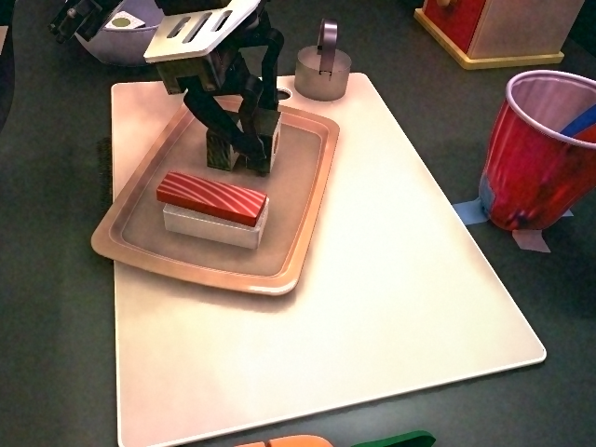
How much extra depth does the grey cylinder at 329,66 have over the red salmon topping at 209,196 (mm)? 135
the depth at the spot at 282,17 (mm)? 654
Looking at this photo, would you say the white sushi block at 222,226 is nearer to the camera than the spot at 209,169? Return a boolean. True
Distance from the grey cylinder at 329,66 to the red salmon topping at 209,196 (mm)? 213
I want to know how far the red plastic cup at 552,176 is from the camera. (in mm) 354
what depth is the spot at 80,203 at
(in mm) 390
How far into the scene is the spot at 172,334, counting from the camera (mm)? 314
